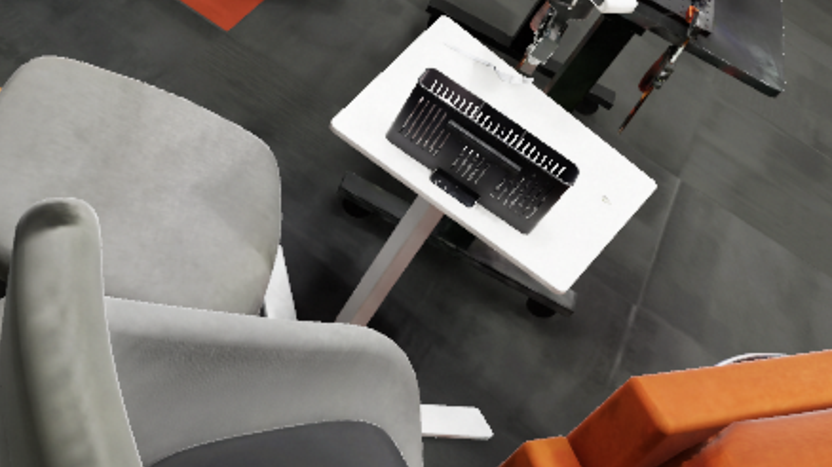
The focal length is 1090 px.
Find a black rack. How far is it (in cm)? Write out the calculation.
Position in the image: (530, 200)
Edge pixels: (410, 95), (560, 198)
Span in the image = sqrt((560 - 410)^2 + (198 - 95)^2) = 182 px
True span: about 25.4 cm
Depth = focal length * true span / span in the image = 1090 * 25.4 / 182 = 152.1 cm
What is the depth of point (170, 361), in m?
1.375
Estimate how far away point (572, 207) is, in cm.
166.0
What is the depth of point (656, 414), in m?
1.287
